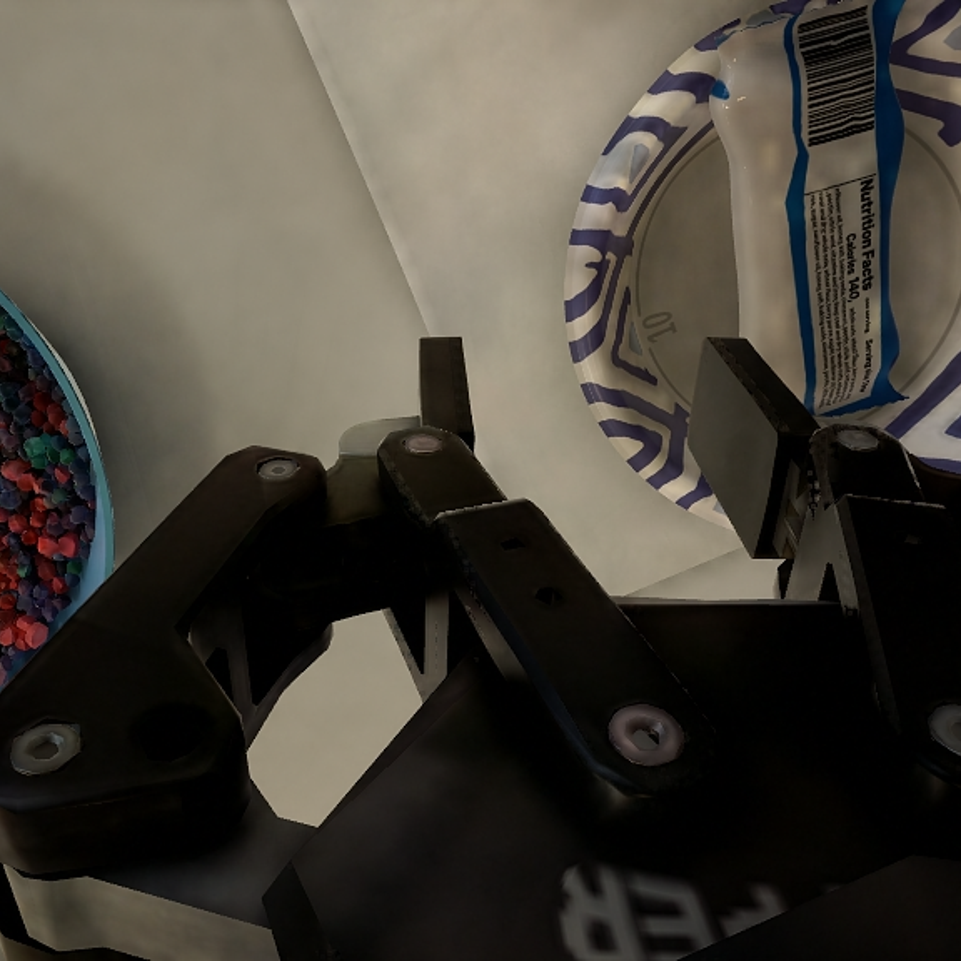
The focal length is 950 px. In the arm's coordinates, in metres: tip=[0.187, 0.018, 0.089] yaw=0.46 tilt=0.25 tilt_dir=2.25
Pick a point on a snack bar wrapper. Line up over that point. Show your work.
Snack bar wrapper: at (835, 139)
Where the gripper would land: (519, 302)
Error right in the picture ≈ 0.076 m
Error up in the picture ≈ 0.046 m
Picture right, in the arm's axes = (cos(yaw), sin(yaw)) = (cos(0.46), sin(0.46)) = (0.896, 0.444)
Picture up, in the arm's axes = (-sin(yaw), cos(yaw)) = (-0.444, 0.896)
Move = error right · picture right + error up · picture up = 0.076 · (0.896, 0.444) + 0.046 · (-0.444, 0.896) = (0.048, 0.075) m
Target = tip + move = (0.187, 0.018) + (0.048, 0.075) = (0.235, 0.093) m
Distance to move = √(0.048² + 0.075²) = 0.089 m
Lined up to begin with (within 0.02 m)? 0.089 ≥ 0.02, so no
